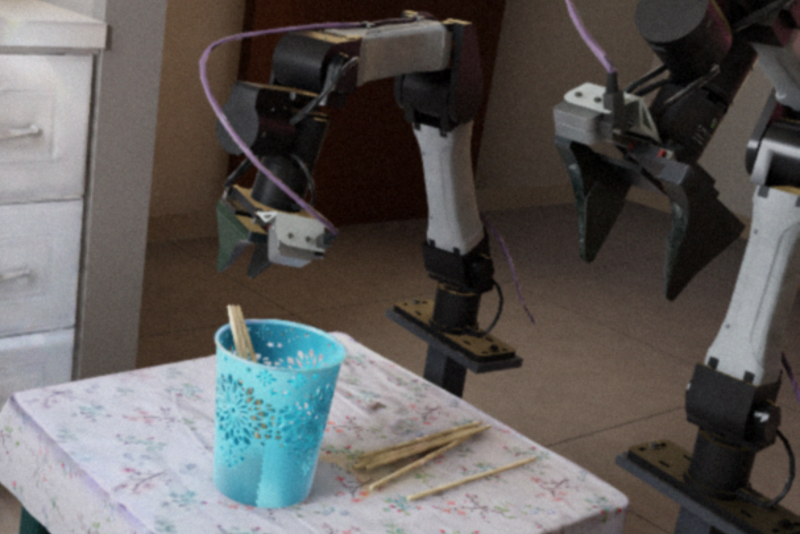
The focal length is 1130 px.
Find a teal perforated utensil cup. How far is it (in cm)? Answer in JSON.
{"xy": [291, 480], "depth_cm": 111.3}
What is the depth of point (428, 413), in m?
1.36
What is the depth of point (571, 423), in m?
2.42
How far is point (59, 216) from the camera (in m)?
1.73
